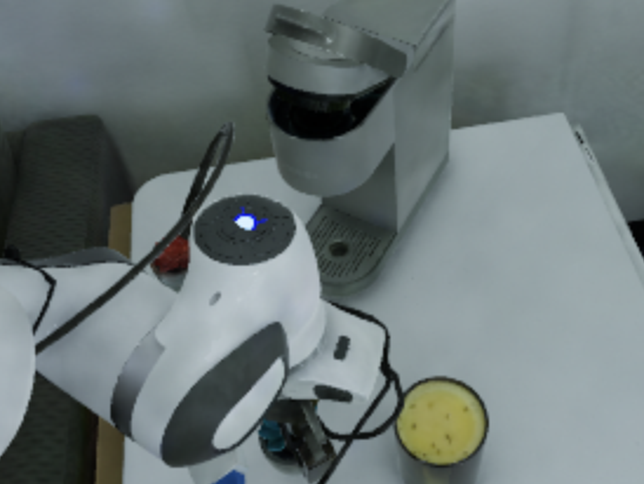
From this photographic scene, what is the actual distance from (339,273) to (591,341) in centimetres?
29.8

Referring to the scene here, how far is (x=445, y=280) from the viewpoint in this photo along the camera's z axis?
3.302ft

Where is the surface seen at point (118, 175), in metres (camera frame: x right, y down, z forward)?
(-0.324, -0.112, 1.372)

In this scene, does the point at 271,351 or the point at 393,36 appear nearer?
the point at 271,351

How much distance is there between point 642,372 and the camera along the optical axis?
91.3 cm

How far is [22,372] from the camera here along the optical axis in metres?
0.38

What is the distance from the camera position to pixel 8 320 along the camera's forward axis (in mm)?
382

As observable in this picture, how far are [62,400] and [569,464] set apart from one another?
58.0 cm

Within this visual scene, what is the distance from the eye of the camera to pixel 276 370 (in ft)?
1.92

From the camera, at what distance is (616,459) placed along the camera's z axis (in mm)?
862

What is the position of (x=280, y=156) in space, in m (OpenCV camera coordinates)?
(-0.040, -0.086, 0.829)

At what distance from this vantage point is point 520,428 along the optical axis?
2.926 ft

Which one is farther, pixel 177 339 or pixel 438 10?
pixel 438 10

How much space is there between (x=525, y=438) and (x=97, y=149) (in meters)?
0.75

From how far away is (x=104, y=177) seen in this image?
1282 millimetres

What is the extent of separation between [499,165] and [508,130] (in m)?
0.07

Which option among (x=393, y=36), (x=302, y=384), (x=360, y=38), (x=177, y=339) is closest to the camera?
(x=177, y=339)
